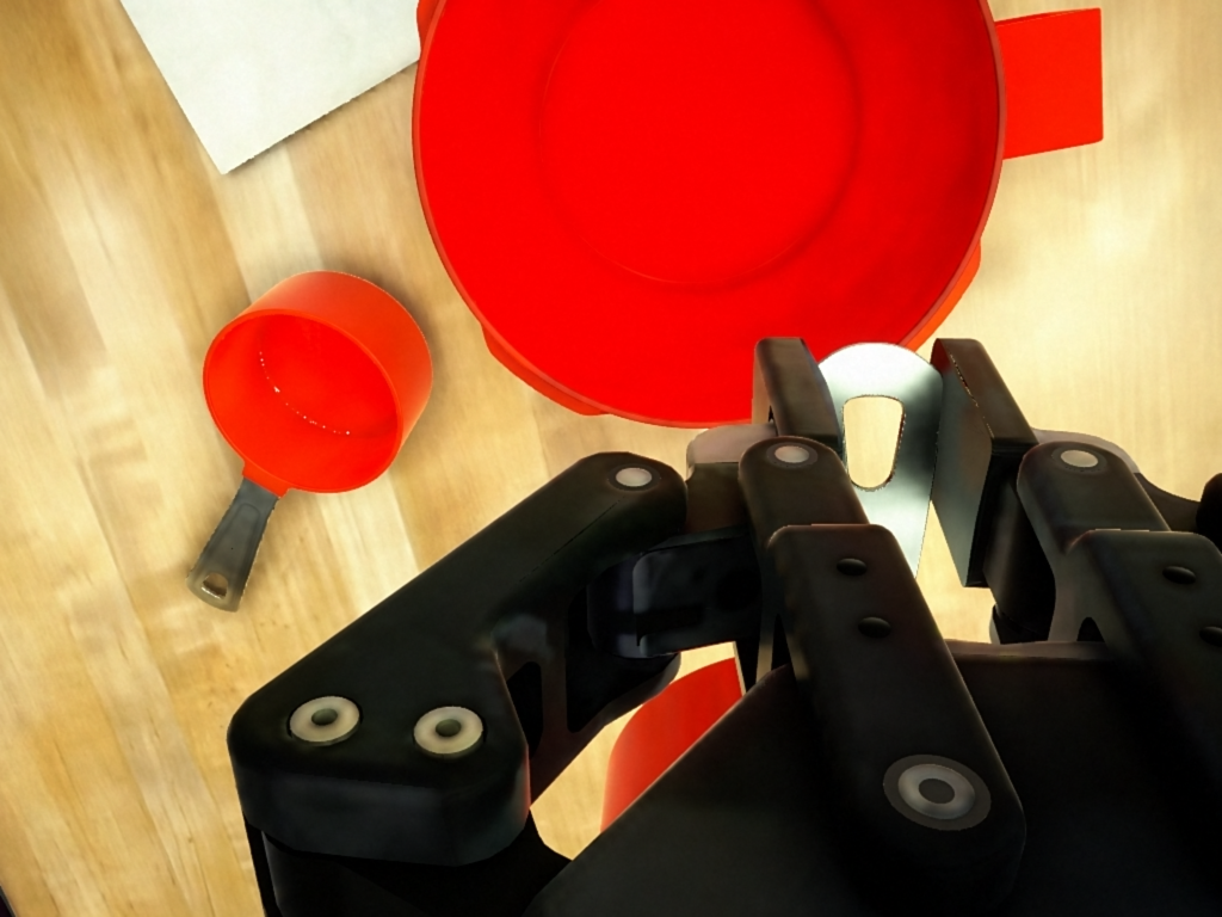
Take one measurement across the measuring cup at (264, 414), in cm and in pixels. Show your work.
Physical span ≈ 5.6 cm
Opposite edges: (206, 354), (338, 492)
Span in the image = √((338 - 206)² + (492 - 354)²) = 191 px
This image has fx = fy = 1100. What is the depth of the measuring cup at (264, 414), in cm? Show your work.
Depth = focal length × physical span / span in the image = 1100 × 5.6 / 191 = 32.3 cm
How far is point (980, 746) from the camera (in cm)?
7.8
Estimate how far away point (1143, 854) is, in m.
0.077
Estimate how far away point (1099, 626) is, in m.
0.099
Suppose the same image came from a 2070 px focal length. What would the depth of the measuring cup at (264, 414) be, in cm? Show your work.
Depth = focal length × physical span / span in the image = 2070 × 5.6 / 191 = 60.7 cm
